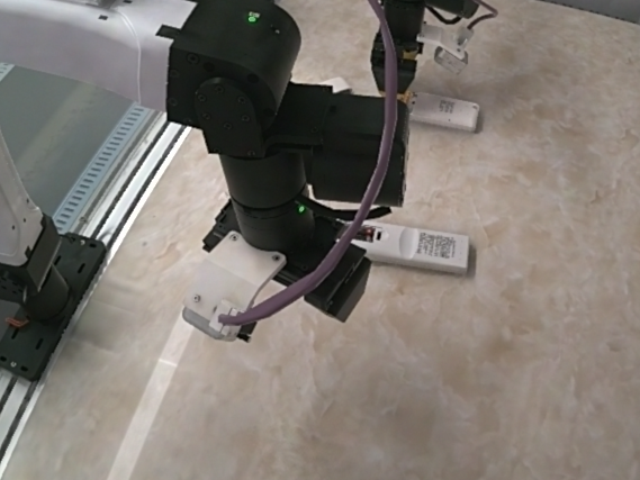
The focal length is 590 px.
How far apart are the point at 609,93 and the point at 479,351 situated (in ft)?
1.74

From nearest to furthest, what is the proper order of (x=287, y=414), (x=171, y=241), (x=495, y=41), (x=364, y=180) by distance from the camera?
(x=364, y=180), (x=287, y=414), (x=171, y=241), (x=495, y=41)

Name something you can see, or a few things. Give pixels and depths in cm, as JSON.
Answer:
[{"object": "short white remote control", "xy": [456, 114], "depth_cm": 81.3}, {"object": "long white remote control", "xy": [436, 257], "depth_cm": 67.1}]

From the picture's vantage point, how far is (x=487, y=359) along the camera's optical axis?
2.004 ft

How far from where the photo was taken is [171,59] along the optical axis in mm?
298

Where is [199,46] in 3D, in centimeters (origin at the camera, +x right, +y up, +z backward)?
(-6.5, 10.1, -29.5)

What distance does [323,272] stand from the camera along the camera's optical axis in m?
0.30

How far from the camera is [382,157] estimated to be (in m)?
0.28

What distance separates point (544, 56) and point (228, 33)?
30.66 inches

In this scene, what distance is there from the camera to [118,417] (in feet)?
1.95

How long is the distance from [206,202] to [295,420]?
0.32 metres

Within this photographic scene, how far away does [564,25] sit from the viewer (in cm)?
98.1

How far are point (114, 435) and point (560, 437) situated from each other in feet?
1.54

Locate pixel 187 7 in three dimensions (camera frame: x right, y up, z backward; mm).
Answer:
(-78, 132, -313)

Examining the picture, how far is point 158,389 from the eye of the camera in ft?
2.01

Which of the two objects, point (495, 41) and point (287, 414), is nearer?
point (287, 414)

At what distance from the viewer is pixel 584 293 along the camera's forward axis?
2.129 feet

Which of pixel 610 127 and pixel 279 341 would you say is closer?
pixel 279 341
